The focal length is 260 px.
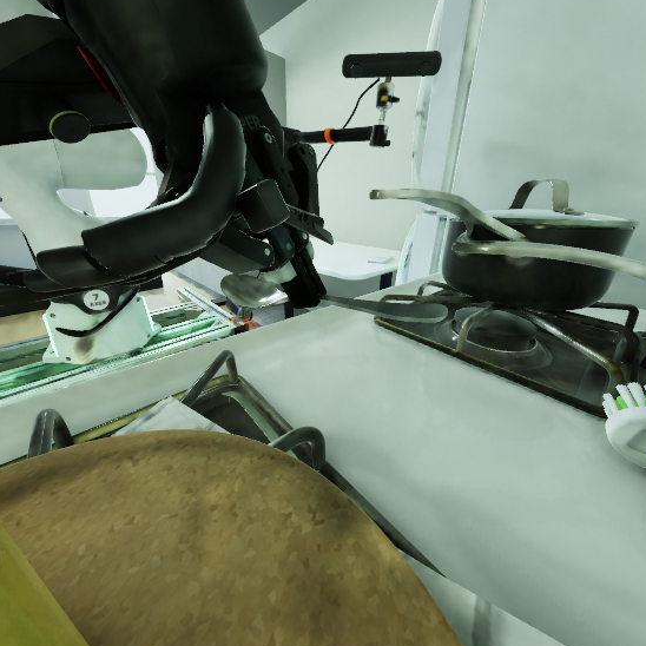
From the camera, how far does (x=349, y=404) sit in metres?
0.197

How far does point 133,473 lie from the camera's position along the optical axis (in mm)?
92

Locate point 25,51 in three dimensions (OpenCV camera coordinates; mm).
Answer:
(-134, -123, 107)

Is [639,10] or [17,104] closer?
[17,104]

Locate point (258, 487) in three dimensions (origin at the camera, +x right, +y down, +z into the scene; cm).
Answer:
(-2.1, 5.2, 8.9)

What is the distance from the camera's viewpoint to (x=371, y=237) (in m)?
1.980

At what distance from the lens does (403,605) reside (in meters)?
0.067

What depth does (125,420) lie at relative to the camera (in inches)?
6.90

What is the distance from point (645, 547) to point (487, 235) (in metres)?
0.234

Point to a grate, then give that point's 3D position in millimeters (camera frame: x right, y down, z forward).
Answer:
(617, 378), at (199, 36, 186)

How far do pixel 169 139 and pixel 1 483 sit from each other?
0.135 m

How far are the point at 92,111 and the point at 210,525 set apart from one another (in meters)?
0.227

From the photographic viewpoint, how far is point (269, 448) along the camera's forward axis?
102 mm

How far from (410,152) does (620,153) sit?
5.000ft

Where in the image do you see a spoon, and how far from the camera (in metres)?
(399, 315), 0.155 metres

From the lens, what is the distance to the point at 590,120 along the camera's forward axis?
353mm

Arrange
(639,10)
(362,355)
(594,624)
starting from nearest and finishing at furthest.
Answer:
(594,624)
(362,355)
(639,10)

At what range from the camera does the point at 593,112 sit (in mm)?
348

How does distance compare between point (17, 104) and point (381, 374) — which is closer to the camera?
point (17, 104)
